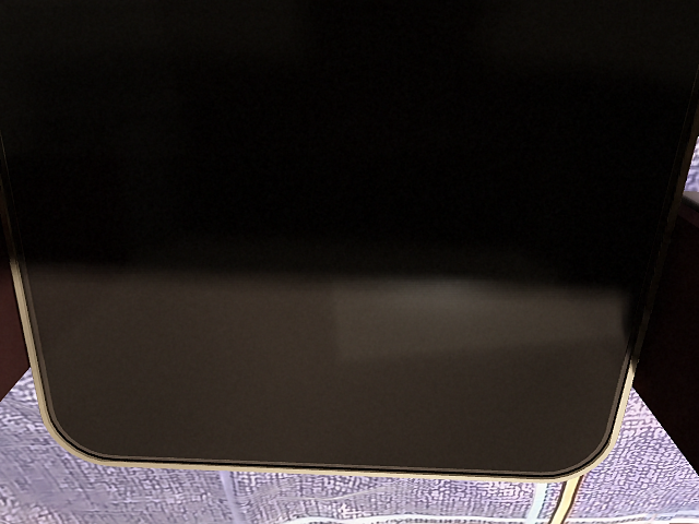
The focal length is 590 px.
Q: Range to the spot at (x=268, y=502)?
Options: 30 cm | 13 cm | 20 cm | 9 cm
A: 30 cm
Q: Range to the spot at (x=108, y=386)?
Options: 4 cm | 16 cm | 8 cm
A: 8 cm
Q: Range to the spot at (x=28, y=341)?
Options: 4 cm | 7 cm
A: 7 cm
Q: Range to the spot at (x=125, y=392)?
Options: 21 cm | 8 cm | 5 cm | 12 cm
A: 8 cm
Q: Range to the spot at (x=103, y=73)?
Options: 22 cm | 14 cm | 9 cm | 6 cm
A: 6 cm
